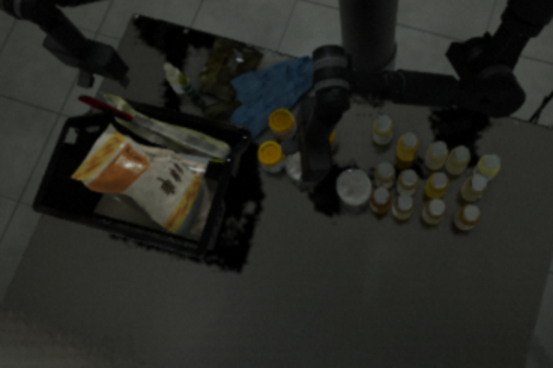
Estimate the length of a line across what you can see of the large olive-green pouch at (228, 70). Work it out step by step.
Actual size ~ 14.5 cm
Edge pixels: (216, 97), (241, 43)
Size in pixels = sqrt((241 - 216)**2 + (97 - 43)**2) = 60 px
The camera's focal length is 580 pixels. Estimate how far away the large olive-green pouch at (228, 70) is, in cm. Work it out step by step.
Depth = focal length * actual size / size in pixels = 580 * 14.5 / 60 = 140.2 cm
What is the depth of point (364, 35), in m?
1.578
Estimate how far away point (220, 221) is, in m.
1.264
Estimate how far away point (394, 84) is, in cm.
96.2
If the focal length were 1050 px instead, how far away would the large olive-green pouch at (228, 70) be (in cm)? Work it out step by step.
Depth = focal length * actual size / size in pixels = 1050 * 14.5 / 60 = 253.8 cm
